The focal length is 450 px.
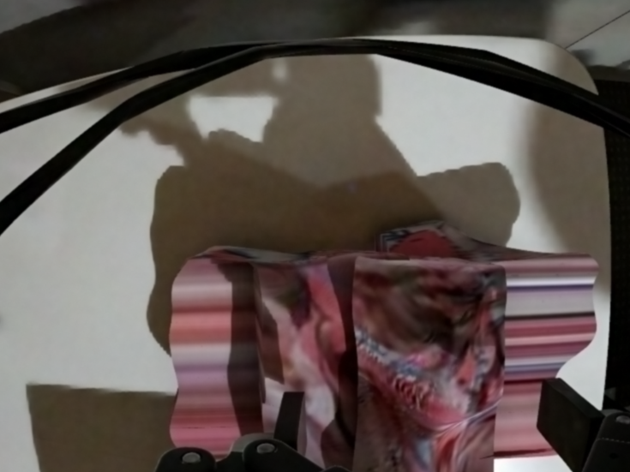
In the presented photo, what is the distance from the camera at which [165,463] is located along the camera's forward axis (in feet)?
0.307

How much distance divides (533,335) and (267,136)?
0.186 metres

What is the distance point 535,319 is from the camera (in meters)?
0.205

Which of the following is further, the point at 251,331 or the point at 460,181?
the point at 460,181

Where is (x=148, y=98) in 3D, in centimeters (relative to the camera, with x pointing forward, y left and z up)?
(6.9, 2.8, 2.3)

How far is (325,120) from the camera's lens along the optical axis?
0.258m

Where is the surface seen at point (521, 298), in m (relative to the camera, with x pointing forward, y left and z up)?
(0.205, -0.104, -0.031)

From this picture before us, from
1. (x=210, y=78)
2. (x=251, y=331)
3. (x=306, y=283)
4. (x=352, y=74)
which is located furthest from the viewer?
(x=352, y=74)

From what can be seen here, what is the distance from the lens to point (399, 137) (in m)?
0.258

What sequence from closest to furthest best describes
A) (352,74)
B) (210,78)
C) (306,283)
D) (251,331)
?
1. (210,78)
2. (306,283)
3. (251,331)
4. (352,74)

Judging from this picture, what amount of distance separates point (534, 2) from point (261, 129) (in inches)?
22.34

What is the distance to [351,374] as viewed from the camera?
17.8cm

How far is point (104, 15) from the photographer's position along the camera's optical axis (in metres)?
0.513

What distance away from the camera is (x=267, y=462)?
9.5 centimetres

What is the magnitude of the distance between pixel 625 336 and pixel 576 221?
1136 mm

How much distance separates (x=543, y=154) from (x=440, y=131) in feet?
0.235

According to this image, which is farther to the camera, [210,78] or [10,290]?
[10,290]

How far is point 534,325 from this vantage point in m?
0.205

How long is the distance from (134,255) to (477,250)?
20.4 cm

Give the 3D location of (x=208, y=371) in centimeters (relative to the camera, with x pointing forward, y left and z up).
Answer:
(20.8, 5.3, -6.6)

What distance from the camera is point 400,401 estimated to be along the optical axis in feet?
0.508

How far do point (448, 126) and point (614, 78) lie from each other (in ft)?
3.587

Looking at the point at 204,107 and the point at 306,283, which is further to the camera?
the point at 204,107
